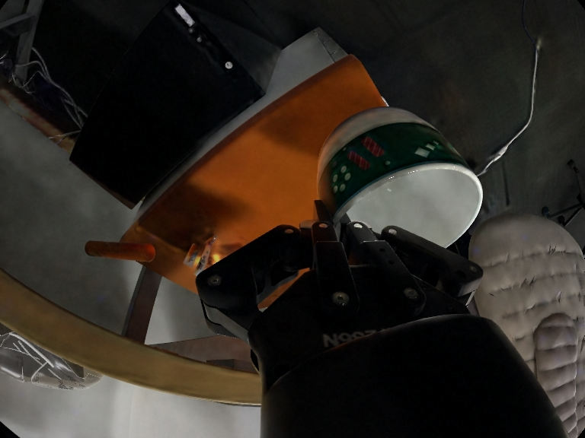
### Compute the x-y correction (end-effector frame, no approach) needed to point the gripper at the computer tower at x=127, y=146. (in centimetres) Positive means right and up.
-33.7, +2.6

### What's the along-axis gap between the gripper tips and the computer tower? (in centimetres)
27.6

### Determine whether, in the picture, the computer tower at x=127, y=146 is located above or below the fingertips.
above

